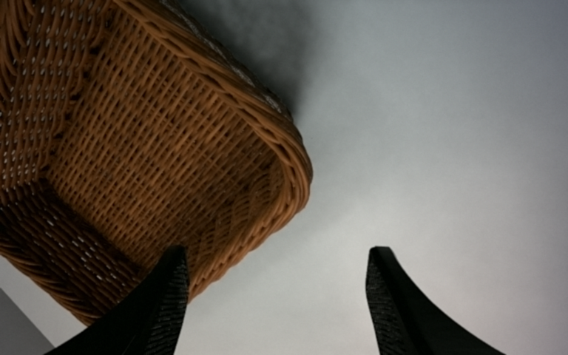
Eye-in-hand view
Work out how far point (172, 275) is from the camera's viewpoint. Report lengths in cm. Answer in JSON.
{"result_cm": 13.7}

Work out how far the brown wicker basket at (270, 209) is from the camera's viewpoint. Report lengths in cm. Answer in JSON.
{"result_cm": 23.0}

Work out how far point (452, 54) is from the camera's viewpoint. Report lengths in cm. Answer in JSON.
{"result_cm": 22.2}

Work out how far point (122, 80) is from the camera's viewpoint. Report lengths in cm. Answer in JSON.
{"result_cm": 29.8}

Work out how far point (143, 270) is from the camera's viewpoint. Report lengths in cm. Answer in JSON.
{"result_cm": 41.4}

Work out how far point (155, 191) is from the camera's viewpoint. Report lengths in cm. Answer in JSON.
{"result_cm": 34.9}

